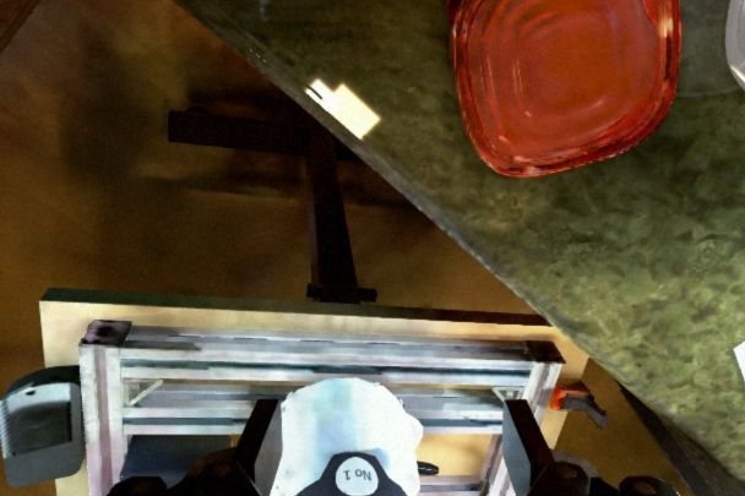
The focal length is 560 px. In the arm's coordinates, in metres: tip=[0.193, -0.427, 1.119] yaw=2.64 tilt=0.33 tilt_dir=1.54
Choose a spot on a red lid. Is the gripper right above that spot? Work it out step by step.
Red lid: pixel (570, 75)
Spot straight below the gripper: (310, 6)
Gap right in the image ≈ 0.162 m
Gap up in the image ≈ 0.064 m, ignoring height (the point only appears below the landing spot because of the viewpoint)
Image right, in the arm's axes = (cos(yaw), sin(yaw)) = (cos(2.64), sin(2.64)) = (-0.877, 0.481)
Image up, in the arm's axes = (-sin(yaw), cos(yaw)) = (-0.481, -0.877)
Move = gap right × image right + gap up × image up = 0.162 × (-0.877, 0.481) + 0.064 × (-0.481, -0.877) = (-0.173, 0.022) m
New position = tip + move = (0.193, -0.427) + (-0.173, 0.022) = (0.020, -0.405) m
Distance to move = √((-0.173)² + 0.022²) = 0.174 m
Lined up (within 0.02 m)? 0.174 ≥ 0.02, so no
